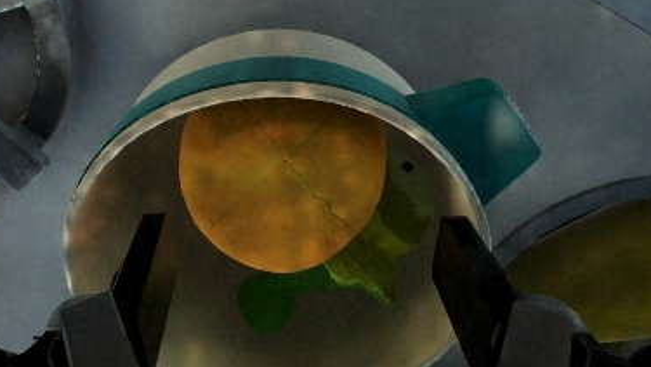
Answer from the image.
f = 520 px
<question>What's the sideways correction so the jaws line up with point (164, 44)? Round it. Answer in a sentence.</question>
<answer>The left/right gap between the gripper fingers and point (164, 44) measures 5 centimeters to the left.</answer>
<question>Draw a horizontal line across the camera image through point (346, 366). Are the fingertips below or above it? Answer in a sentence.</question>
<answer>The fingertips appear above point (346, 366) in the camera image.</answer>
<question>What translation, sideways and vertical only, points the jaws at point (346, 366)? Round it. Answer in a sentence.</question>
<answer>The in-plane displacement between the gripper axis and point (346, 366) amounts to 2 centimeters to the right and 7 centimeters down.</answer>
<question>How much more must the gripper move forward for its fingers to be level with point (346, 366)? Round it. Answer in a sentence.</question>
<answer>Along the gripper's pointing direction, point (346, 366) lies ahead of the fingertips by 1 centimeter.</answer>
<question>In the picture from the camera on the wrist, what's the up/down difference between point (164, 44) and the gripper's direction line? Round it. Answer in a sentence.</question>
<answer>For the arm to point straight at point (164, 44), its up/down shift in the gripper's own frame is 3 centimeters up.</answer>
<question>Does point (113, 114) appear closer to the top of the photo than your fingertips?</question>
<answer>Yes.</answer>
